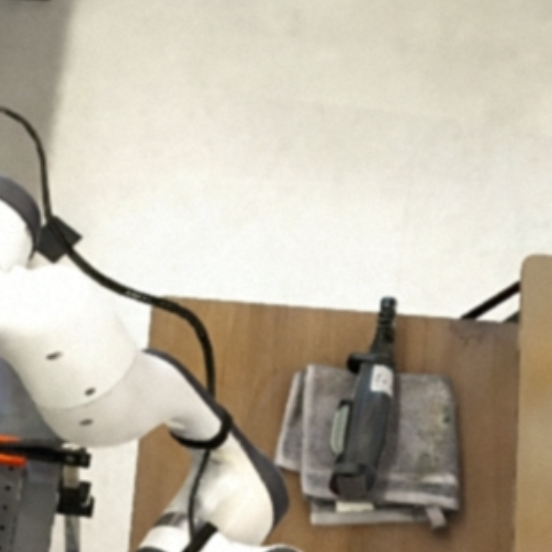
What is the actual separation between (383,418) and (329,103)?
1297 millimetres

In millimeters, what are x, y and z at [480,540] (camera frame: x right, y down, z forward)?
(218, 283, 4476)

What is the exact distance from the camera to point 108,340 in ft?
12.745

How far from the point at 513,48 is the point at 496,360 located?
1.258 metres

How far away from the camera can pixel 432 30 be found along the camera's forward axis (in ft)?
19.084

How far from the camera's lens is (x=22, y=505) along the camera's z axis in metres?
4.466

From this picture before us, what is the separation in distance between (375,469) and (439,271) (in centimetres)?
113.6

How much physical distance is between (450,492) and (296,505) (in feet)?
0.543

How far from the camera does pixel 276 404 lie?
14.984 ft

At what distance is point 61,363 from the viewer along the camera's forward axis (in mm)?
3868

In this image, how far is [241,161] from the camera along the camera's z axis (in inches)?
222.93

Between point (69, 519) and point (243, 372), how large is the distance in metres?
0.247

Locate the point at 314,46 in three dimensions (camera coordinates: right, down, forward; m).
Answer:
(0.053, -0.316, 5.789)

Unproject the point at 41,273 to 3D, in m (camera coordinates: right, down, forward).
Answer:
(-0.217, -0.002, 3.884)

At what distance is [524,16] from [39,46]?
2.221 ft

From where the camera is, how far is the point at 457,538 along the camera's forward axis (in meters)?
4.476

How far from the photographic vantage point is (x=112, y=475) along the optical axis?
17.555 ft

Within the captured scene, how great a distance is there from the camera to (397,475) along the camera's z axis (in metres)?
4.495
